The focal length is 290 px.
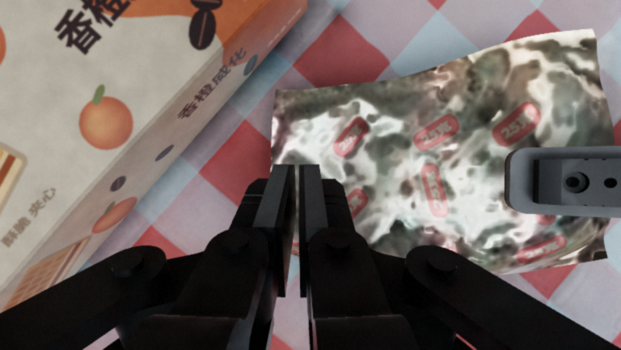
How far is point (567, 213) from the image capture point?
0.094 metres

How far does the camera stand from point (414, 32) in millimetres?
168

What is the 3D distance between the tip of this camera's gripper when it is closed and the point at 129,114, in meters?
0.073

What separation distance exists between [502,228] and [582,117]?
54mm

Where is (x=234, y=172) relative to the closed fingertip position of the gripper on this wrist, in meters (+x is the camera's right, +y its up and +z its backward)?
(-0.038, 0.010, -0.070)

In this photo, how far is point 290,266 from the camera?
0.170 metres

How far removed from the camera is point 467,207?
0.124 m

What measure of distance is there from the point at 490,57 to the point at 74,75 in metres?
0.169

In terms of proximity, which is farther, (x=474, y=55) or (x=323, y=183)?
(x=474, y=55)

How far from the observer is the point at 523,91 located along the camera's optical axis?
123mm

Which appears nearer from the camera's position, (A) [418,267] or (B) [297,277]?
(A) [418,267]

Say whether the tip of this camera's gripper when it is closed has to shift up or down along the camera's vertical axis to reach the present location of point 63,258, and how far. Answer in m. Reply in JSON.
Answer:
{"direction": "down", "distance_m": 0.031}

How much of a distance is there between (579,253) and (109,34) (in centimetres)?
21.0

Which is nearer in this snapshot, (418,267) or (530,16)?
(418,267)

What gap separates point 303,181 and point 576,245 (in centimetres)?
12.0

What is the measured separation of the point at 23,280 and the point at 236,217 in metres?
0.118

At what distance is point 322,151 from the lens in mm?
143

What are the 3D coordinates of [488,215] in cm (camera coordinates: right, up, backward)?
(7.4, -1.7, -12.1)

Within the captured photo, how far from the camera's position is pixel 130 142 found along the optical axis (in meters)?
0.113

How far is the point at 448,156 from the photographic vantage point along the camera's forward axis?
0.419 feet

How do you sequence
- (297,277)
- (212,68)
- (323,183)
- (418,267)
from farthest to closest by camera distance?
(297,277) > (212,68) > (323,183) > (418,267)

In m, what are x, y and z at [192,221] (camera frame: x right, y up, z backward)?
(-0.067, -0.026, -0.167)

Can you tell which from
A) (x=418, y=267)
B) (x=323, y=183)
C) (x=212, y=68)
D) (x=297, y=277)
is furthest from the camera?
(x=297, y=277)

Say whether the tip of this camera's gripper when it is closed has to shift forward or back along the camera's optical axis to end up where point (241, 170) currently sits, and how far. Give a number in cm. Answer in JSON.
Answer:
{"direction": "forward", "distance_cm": 7.1}

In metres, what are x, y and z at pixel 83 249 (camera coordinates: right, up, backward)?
(-0.117, -0.039, -0.152)

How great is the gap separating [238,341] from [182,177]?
14.4 cm

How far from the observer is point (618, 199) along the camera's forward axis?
0.084 m
